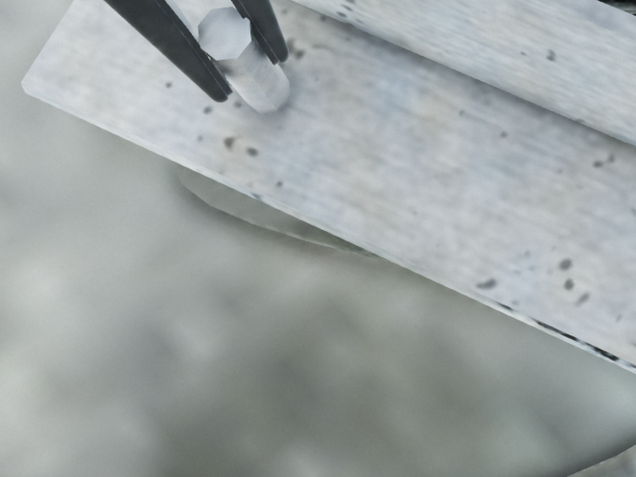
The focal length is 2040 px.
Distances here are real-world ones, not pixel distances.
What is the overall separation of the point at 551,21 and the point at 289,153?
0.182ft

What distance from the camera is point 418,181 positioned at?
0.353 metres

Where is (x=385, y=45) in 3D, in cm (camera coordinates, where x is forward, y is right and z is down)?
(36.4, 1.2, -3.4)

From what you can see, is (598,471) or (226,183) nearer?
(226,183)

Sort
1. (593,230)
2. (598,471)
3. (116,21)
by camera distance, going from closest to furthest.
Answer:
(593,230), (116,21), (598,471)

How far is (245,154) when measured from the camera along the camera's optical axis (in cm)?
35.8

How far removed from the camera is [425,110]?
358 millimetres

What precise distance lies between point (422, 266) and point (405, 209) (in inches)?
0.44

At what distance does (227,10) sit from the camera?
0.996 ft

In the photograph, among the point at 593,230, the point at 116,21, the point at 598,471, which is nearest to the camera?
the point at 593,230

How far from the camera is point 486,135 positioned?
0.355 meters

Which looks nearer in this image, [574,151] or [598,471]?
[574,151]

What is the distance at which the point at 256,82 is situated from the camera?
1.073ft

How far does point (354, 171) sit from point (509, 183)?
2.7 cm

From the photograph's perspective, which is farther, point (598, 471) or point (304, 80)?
point (598, 471)

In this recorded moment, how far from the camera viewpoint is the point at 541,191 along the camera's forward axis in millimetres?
350

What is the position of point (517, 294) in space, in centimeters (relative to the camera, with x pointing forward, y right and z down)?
(34.3, 3.3, 0.9)

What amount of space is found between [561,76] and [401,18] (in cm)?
3.0

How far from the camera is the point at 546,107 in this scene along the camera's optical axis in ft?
1.166

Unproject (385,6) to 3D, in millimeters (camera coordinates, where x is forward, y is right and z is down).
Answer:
(352, 12, -40)

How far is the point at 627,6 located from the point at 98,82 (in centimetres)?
14.0

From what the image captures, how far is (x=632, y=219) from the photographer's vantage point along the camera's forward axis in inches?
13.62
